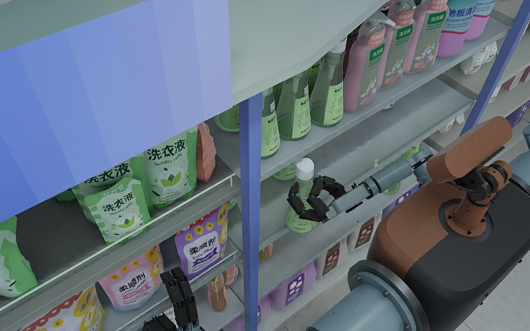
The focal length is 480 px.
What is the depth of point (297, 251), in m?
1.588
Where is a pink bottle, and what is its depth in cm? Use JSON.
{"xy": [367, 58], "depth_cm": 103.8}
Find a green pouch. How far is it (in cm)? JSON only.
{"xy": [113, 223], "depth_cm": 84.3}
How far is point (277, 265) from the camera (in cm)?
155.1
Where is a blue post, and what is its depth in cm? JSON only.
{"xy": [252, 179], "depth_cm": 93.6}
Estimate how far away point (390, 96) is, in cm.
119.7
